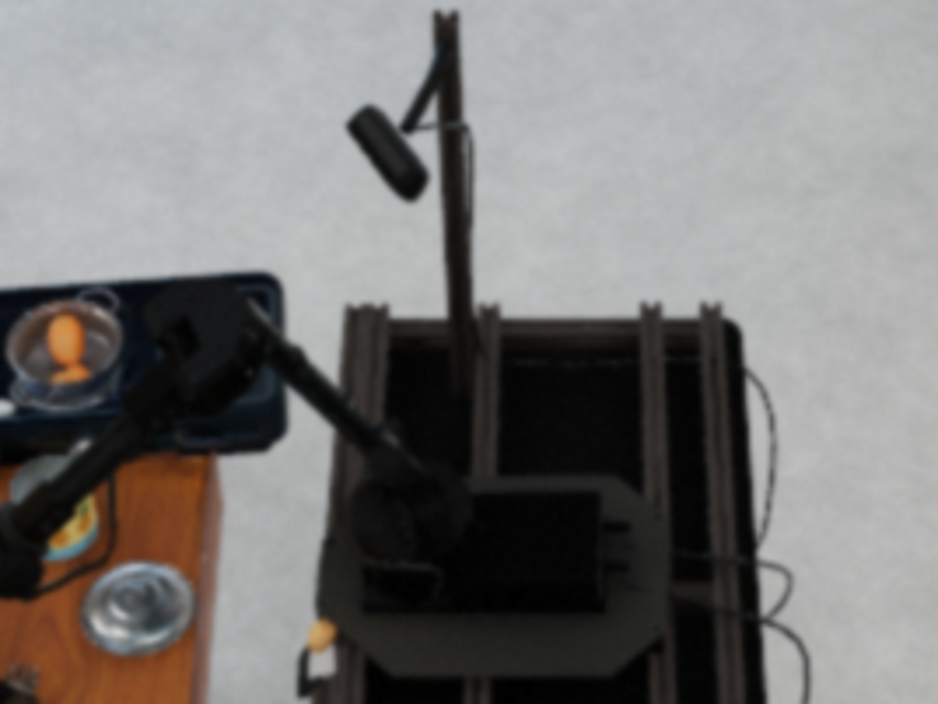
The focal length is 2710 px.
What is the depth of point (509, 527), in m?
2.159
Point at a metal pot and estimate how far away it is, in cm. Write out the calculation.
Pixel: (33, 366)
Endpoints: (7, 358), (122, 337)
Apparent size = √((122 − 7)² + (358 − 337)²) = 117 px
Actual size ≈ 9.9 cm
Depth = focal length × actual size ÷ apparent size = 2710 × 9.9 ÷ 117 = 229.3 cm
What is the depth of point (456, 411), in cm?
239.8
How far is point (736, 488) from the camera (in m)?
2.324
